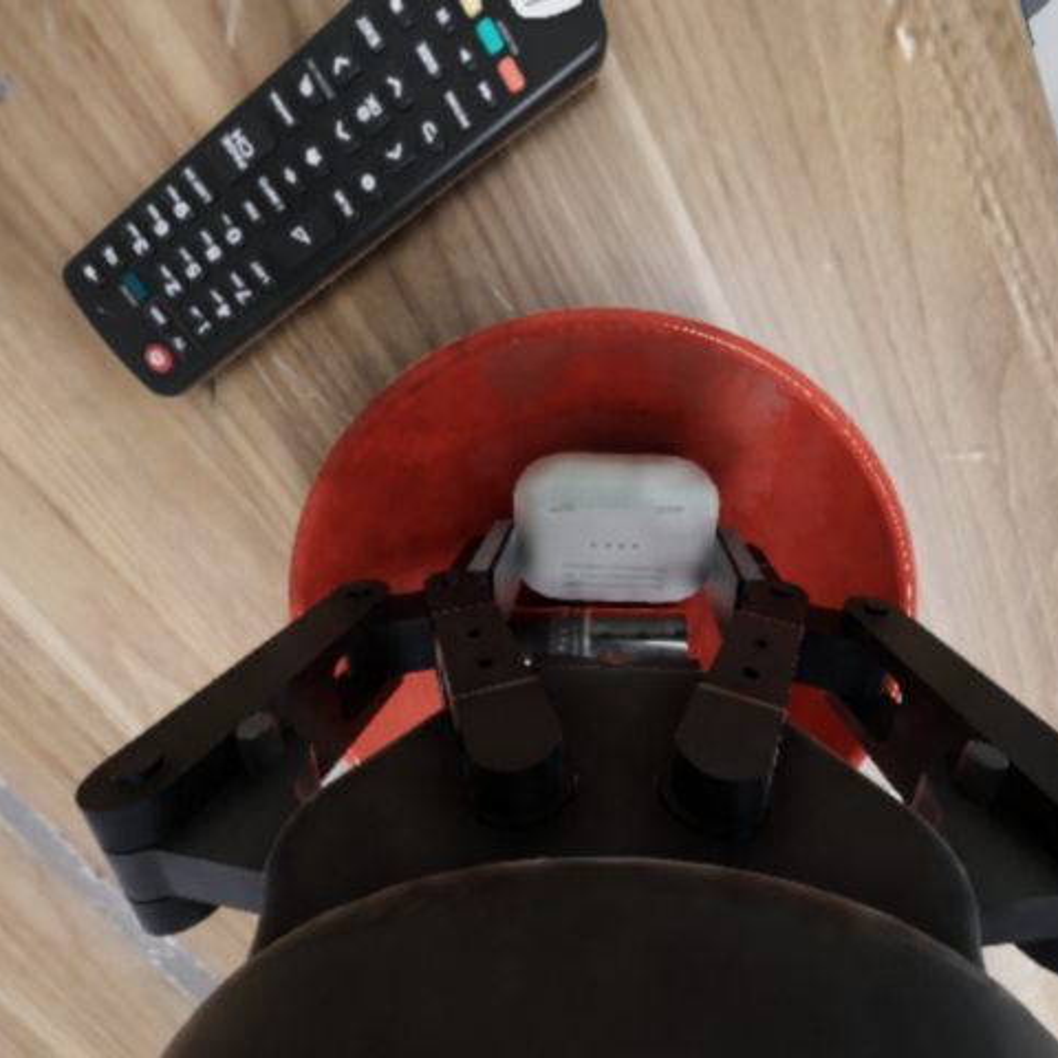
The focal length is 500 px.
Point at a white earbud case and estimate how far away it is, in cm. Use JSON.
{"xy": [596, 534], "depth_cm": 14.2}
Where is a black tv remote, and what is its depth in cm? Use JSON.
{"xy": [247, 217], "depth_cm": 14.0}
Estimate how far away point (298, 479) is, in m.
0.179
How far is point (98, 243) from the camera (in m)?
0.144
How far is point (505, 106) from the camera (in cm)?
13.0
